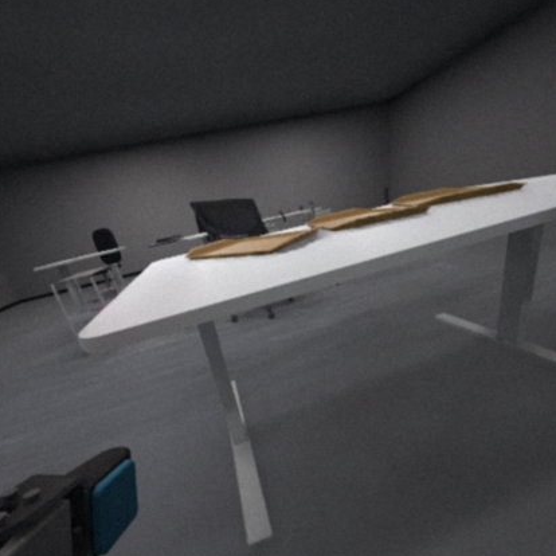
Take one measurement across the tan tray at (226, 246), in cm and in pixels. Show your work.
Physical size ≈ 41.6 cm
Edges: (185, 255), (306, 238)
Size in pixels = √((306 - 185)² + (255 - 238)²) = 122 px
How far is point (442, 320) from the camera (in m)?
1.381
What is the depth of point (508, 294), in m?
1.047
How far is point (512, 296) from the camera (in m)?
1.034
